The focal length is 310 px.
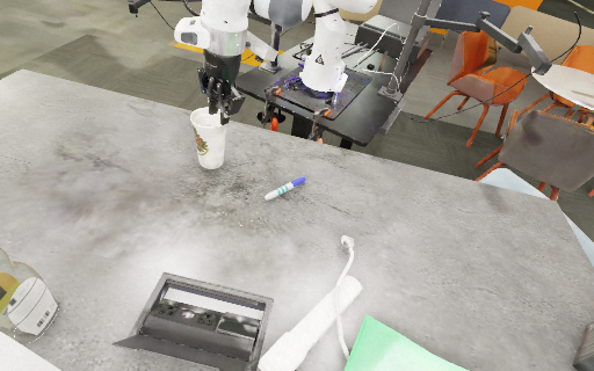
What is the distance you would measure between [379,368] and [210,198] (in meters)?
0.52

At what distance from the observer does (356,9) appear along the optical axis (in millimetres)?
994

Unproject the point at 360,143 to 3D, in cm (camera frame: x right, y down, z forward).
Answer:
(21.9, -14.6, 108.0)

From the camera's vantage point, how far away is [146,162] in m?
0.84

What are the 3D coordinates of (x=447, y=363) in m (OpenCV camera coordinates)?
(0.264, 0.313, 0.549)

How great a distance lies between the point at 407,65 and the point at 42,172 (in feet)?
5.28

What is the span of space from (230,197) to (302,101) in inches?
22.02

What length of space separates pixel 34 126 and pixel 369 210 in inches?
37.54

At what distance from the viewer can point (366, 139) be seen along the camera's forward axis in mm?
1091

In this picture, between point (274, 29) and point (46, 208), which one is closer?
point (46, 208)

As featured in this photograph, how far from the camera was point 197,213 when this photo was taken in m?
0.74

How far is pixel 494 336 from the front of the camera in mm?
640

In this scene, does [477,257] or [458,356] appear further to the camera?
[477,257]

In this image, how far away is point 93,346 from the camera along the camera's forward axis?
0.52 meters

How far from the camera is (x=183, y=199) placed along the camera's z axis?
0.77m

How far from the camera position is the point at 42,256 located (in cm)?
61.1

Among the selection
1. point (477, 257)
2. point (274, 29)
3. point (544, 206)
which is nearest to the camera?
point (477, 257)
